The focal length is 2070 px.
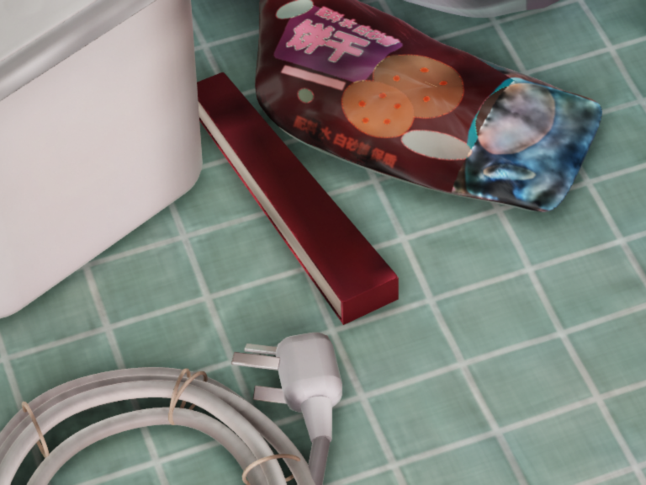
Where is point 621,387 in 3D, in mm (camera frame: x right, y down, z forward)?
(133, 65, 922)

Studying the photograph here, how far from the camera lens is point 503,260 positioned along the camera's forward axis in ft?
3.183

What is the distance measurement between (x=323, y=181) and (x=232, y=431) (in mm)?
156

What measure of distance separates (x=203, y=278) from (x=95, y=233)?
5.4 cm

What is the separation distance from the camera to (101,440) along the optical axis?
91.1 centimetres

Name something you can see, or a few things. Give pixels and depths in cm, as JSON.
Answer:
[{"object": "white bin", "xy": [19, 173], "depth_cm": 89.6}, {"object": "dark red box", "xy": [325, 243], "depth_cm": 95.7}, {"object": "snack packet", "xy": [440, 93], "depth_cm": 100.7}]

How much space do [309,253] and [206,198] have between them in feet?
0.237

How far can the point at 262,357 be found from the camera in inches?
36.00

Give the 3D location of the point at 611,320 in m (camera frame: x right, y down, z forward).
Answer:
(0.132, 0.036, 0.946)

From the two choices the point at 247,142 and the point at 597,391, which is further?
the point at 247,142

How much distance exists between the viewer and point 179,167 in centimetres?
98.1

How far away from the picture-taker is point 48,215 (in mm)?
928

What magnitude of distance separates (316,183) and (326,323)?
7.3 centimetres

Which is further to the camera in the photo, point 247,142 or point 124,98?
point 247,142

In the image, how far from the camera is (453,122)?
3.276 feet

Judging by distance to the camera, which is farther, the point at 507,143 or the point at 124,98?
the point at 507,143

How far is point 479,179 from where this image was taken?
38.76 inches

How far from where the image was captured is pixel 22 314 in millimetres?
957
